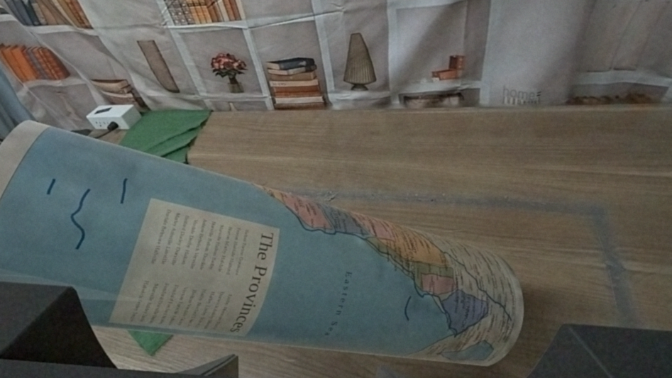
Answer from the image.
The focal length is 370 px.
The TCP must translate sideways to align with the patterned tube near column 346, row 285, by 0.9 inches right.
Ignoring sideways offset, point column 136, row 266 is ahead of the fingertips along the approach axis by 3.1 inches.
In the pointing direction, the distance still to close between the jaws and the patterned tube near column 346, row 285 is 5.1 inches.
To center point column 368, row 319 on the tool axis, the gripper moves 1.6 inches right and 3.9 inches down.
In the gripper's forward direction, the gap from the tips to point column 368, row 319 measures 5.1 inches.
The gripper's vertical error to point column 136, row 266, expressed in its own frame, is 0.6 inches down.
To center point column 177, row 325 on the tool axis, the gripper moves 3.6 inches left and 2.7 inches down.
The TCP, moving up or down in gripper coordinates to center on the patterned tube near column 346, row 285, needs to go 2.7 inches down.
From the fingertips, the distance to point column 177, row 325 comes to 5.6 inches.
